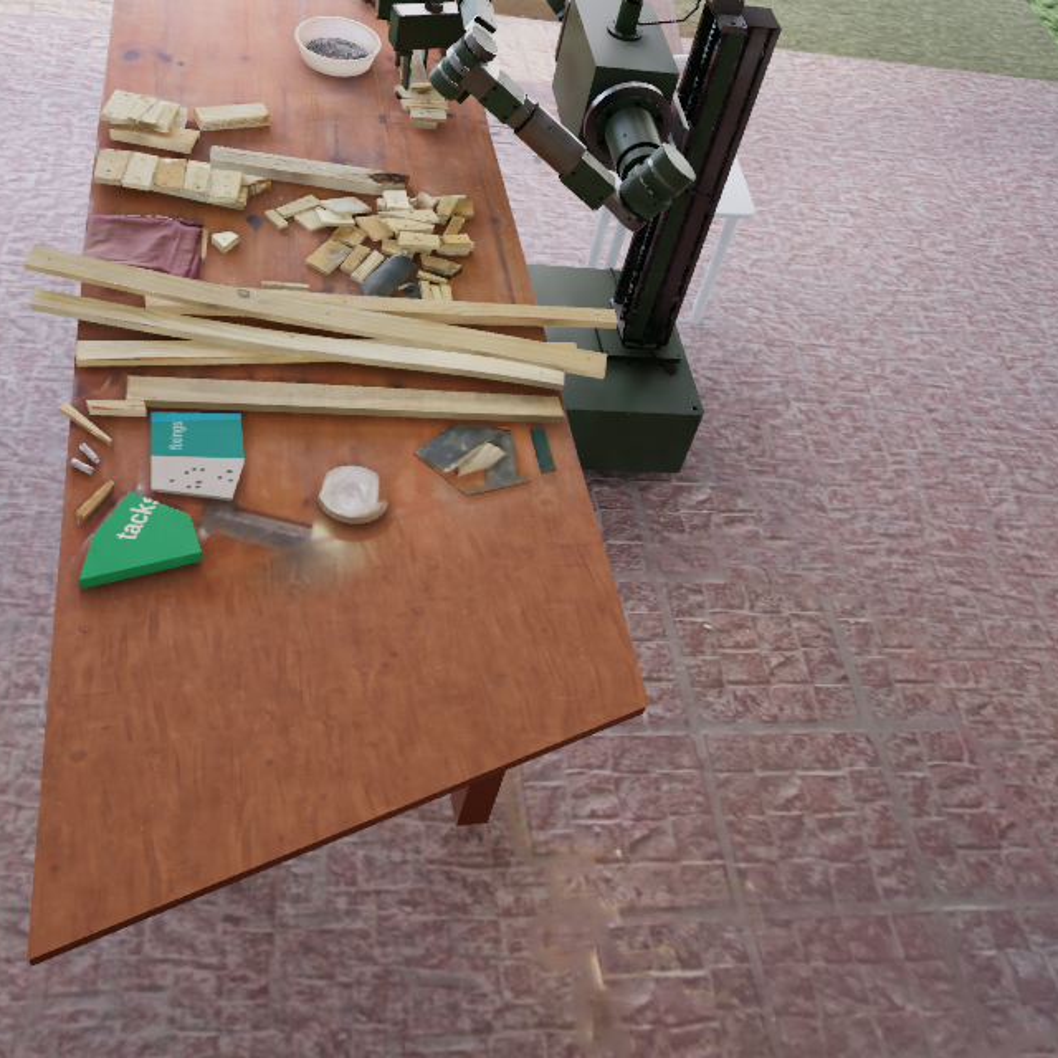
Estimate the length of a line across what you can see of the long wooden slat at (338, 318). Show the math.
Physical size ≈ 93.3 cm
Edge pixels: (26, 258), (604, 369)
Size in pixels = √((604 − 26)² + (369 − 258)²) = 589 px
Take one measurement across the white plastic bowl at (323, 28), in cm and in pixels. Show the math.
Physical size ≈ 17.3 cm
Edge pixels: (299, 46), (380, 46)
Size in pixels = 380 − 299 = 81 px
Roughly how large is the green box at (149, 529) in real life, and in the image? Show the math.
Physical size ≈ 13.7 cm
Edge pixels: (91, 543), (191, 520)
Size in pixels = √((191 − 91)² + (543 − 520)²) = 103 px
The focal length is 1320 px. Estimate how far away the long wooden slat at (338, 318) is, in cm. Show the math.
Depth = focal length × physical size / size in pixels = 1320 × 93.3 / 589 = 209.1 cm
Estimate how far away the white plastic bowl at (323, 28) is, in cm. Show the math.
Depth = focal length × physical size / size in pixels = 1320 × 17.3 / 81 = 281.9 cm
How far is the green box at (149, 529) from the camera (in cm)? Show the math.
Depth = focal length × physical size / size in pixels = 1320 × 13.7 / 103 = 175.6 cm
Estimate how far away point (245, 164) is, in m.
2.380
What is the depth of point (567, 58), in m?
2.621
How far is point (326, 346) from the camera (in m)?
2.086
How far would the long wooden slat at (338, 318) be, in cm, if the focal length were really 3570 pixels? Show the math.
Depth = focal length × physical size / size in pixels = 3570 × 93.3 / 589 = 565.5 cm
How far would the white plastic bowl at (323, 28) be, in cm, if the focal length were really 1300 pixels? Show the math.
Depth = focal length × physical size / size in pixels = 1300 × 17.3 / 81 = 277.7 cm
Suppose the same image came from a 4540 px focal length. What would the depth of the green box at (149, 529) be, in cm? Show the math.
Depth = focal length × physical size / size in pixels = 4540 × 13.7 / 103 = 603.9 cm
